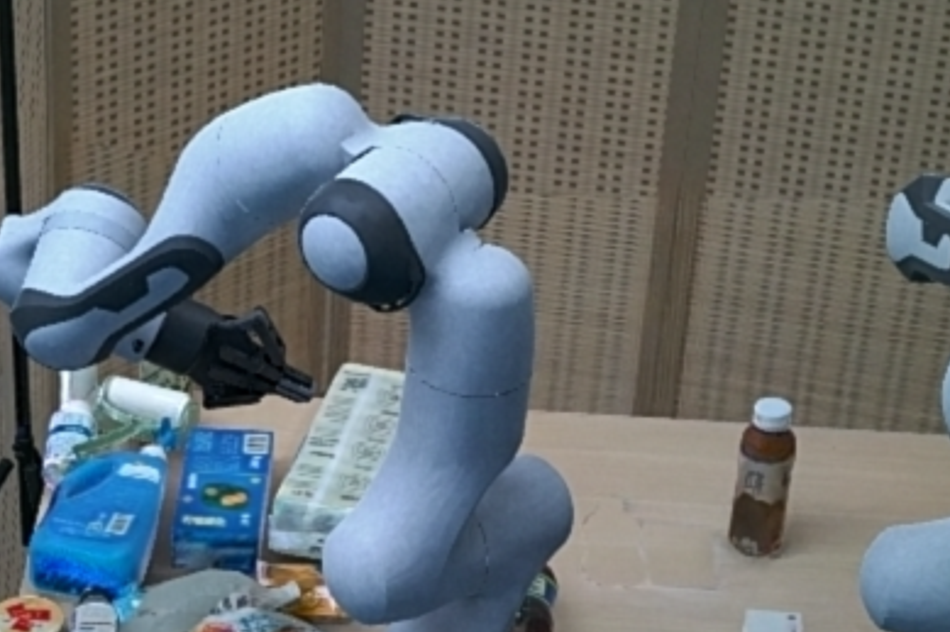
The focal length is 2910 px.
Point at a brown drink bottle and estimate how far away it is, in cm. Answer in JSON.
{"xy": [753, 506], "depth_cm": 318.0}
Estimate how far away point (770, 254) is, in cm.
415.1
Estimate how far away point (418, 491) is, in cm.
254.1
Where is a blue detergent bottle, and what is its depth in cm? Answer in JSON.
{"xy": [91, 516], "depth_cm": 311.3}
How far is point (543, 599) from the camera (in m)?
3.048
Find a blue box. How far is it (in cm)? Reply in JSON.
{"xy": [233, 503], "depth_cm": 317.7}
